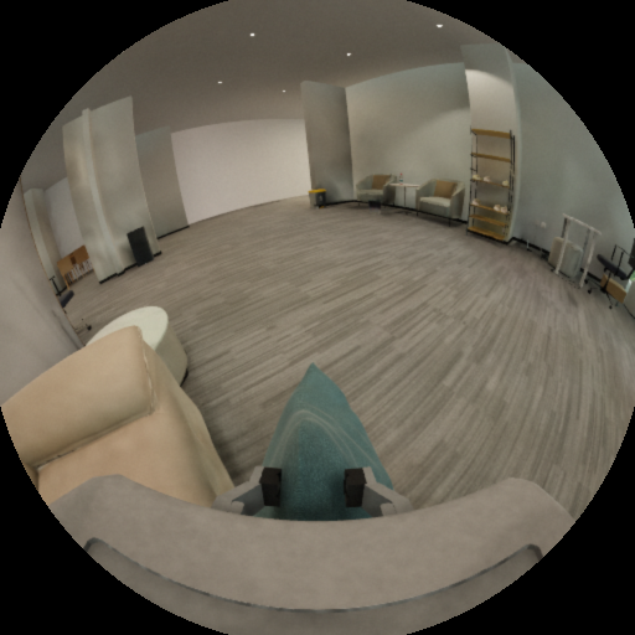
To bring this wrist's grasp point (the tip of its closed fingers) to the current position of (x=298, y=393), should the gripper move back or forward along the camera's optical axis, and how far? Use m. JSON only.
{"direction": "forward", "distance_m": 0.228}

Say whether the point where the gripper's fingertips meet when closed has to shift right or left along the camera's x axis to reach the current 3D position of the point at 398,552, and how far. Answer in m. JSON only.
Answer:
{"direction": "right", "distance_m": 0.027}

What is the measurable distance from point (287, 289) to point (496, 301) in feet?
5.112

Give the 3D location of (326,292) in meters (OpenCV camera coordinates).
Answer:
(0.064, -0.175, 1.552)

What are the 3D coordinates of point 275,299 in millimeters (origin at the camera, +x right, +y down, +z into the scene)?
(-284, -123, 1534)

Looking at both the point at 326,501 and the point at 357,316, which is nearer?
the point at 326,501

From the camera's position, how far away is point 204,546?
38 millimetres

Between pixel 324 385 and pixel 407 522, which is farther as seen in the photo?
pixel 324 385

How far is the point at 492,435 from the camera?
1.967 ft

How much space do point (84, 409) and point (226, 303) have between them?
1.308 metres

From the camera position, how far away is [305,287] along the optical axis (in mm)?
1638

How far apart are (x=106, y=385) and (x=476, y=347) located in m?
1.467

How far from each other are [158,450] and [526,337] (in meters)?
1.723

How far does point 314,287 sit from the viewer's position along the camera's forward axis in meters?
1.626

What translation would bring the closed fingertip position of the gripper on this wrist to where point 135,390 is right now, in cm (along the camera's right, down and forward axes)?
(-42.3, 7.9, 28.5)

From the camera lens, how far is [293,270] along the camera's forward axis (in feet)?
6.223

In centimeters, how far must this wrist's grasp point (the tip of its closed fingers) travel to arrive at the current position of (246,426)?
80.1

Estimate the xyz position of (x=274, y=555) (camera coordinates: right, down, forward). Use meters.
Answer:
(-0.013, 0.072, 0.041)

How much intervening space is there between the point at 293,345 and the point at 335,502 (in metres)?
1.056

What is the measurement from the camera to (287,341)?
3.845 ft

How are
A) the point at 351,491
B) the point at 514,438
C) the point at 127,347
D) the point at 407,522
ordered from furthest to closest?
the point at 514,438 > the point at 127,347 > the point at 351,491 > the point at 407,522

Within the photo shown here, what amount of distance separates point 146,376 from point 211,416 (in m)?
0.454

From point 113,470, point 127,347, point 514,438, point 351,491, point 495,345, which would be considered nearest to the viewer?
point 351,491

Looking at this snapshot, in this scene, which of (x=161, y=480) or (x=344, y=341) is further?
(x=344, y=341)

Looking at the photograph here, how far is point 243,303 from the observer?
5.044ft

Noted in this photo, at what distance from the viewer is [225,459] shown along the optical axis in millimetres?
664

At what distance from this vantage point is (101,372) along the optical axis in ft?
1.158
